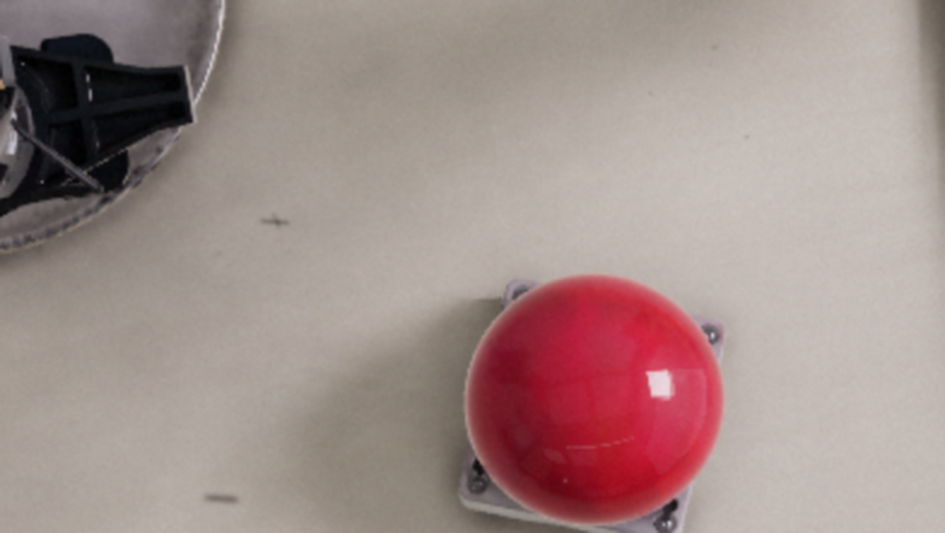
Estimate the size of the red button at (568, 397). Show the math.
True size ≈ 8.9 cm
Edge pixels: (468, 376), (720, 430)
Apparent size = √((720 - 468)² + (430 - 376)²) = 258 px
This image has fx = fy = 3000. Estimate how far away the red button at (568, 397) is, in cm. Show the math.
Depth = focal length × true size / apparent size = 3000 × 8.9 / 258 = 103.5 cm
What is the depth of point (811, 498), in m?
1.09
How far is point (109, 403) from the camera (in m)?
1.12
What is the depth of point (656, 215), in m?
1.11
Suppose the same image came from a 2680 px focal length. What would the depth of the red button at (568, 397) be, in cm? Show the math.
Depth = focal length × true size / apparent size = 2680 × 8.9 / 258 = 92.4 cm
